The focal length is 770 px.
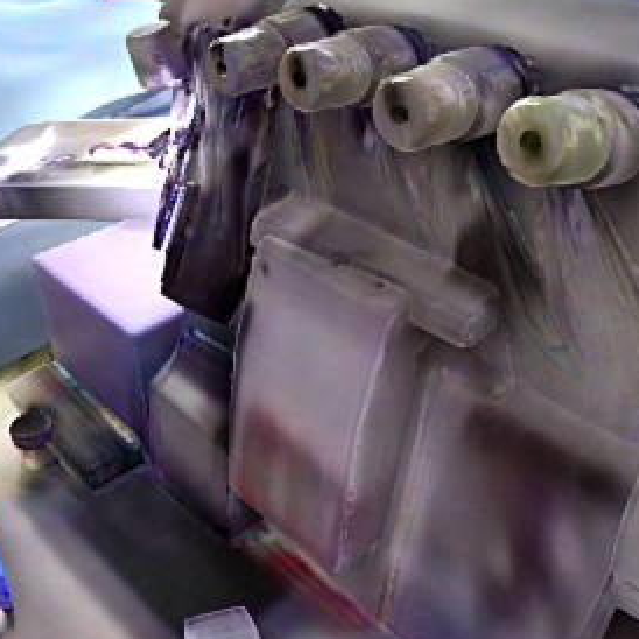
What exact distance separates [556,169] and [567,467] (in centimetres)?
10.2

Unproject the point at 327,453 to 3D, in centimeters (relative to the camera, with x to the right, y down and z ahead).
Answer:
(0.2, 4.3, 24.3)

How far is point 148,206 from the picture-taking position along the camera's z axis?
0.399 m

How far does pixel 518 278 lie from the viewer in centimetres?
20.6

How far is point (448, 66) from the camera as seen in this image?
0.560 feet

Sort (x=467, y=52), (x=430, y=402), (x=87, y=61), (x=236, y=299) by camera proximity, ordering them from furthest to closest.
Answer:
(x=87, y=61) → (x=236, y=299) → (x=430, y=402) → (x=467, y=52)

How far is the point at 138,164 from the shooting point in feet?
1.385

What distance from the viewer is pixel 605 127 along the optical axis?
5.80 inches

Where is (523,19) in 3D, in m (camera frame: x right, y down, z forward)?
(0.057, -0.085, 0.201)

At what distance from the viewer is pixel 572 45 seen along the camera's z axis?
187 mm

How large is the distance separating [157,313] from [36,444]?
3.74 inches

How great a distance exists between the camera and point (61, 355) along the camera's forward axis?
39.0cm

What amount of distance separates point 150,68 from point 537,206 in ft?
0.566

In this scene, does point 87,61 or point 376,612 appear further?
point 87,61

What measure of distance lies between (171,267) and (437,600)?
15.9 cm

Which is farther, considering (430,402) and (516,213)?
(430,402)

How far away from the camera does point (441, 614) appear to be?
9.95 inches
